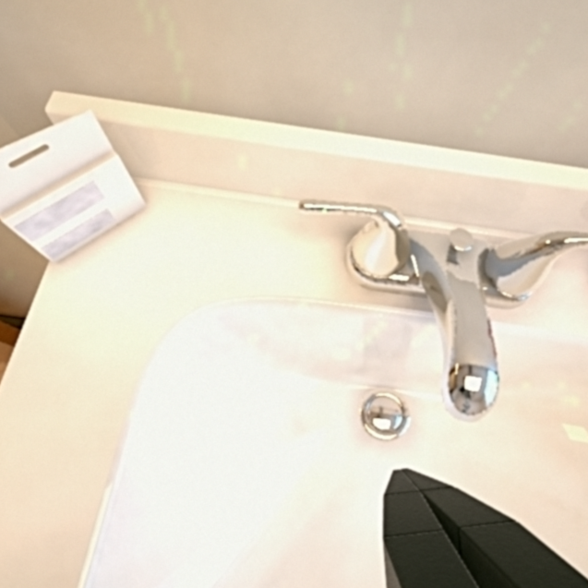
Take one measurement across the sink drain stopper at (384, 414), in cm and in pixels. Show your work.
Actual size: about 3.6 cm
Opposite edges: (384, 396), (384, 432)
Apparent size = 432 - 396 = 36 px
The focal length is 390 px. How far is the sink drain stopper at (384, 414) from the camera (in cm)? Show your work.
Distance from the camera = focal length * actual size / apparent size = 390 * 3.6 / 36 = 39.0 cm
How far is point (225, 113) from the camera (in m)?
0.287
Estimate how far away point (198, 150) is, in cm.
28.4
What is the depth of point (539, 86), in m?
0.237
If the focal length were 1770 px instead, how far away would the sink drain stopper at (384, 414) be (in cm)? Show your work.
Distance from the camera = focal length * actual size / apparent size = 1770 * 3.6 / 36 = 177.0 cm
